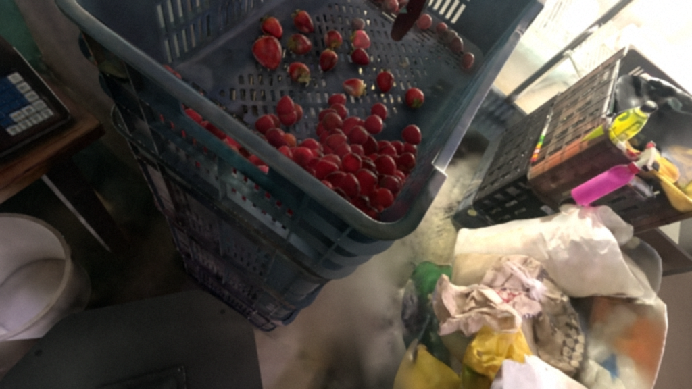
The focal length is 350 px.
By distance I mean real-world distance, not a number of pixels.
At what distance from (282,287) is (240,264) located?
0.122 m

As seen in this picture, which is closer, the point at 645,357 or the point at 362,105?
the point at 362,105

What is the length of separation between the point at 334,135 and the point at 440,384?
3.124 ft

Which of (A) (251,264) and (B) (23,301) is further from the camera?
(B) (23,301)

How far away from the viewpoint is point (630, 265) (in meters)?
1.091

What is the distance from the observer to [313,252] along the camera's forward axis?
434 millimetres

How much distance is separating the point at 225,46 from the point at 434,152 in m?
0.366

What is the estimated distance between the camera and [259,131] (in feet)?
1.576

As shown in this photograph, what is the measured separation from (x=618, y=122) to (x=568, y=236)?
0.349m

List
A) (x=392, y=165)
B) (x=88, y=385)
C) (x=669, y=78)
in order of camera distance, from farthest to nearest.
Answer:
(x=669, y=78) > (x=88, y=385) > (x=392, y=165)

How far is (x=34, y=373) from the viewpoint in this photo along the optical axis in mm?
745

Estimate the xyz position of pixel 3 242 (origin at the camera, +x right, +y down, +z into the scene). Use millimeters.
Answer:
(-865, 120, 885)

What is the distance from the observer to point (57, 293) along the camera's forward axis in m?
0.778

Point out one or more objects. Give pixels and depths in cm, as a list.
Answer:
- plastic crate (266, 305): 86.7 cm
- yellow bottle (632, 119): 95.3 cm
- red strawberry (273, 23): 56.1 cm
- white sack (600, 253): 98.9 cm

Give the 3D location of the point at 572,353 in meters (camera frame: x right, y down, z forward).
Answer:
(0.665, 0.467, 1.030)

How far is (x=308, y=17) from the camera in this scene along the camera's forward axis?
0.587 metres

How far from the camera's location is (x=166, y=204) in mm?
674

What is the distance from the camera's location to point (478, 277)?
1.036 m
